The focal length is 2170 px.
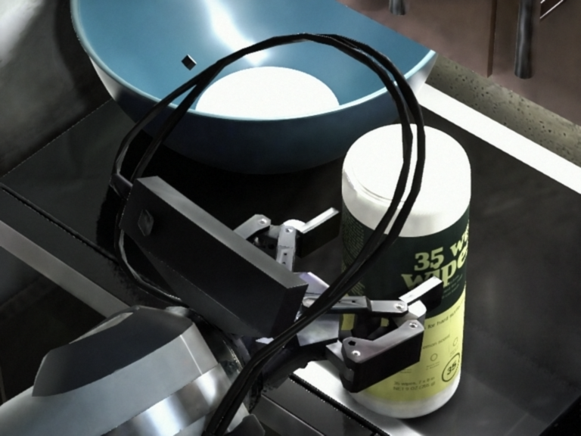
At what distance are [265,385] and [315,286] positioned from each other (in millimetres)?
85

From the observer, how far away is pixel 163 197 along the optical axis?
1.304 metres

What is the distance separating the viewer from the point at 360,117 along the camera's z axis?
1584 millimetres

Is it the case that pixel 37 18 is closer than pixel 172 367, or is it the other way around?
pixel 172 367

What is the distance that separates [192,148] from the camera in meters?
1.607

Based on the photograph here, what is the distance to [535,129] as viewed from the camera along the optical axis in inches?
69.60

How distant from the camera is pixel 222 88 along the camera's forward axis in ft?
5.786

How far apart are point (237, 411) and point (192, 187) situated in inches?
20.30

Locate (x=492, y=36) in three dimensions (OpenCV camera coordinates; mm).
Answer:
(120, -108, 1289)

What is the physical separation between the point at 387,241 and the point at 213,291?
0.158 meters

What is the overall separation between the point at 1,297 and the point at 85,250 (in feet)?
0.383

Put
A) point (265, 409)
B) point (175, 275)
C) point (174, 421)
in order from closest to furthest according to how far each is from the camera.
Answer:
point (174, 421) → point (175, 275) → point (265, 409)

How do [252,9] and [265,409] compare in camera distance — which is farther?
[252,9]

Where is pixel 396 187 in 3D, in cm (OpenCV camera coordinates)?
(5.8, -1.7, 117.4)

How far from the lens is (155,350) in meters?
1.166

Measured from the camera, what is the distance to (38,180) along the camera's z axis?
1.696 m

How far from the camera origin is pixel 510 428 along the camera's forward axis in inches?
59.50

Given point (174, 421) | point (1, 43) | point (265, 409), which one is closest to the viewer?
point (174, 421)

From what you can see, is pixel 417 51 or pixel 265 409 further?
pixel 417 51

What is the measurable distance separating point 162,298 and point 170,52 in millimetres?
452

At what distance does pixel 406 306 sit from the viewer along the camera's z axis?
1.375 metres

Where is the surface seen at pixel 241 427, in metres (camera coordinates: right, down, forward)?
(-0.026, 0.113, 1.176)

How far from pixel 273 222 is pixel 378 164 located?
0.907 feet
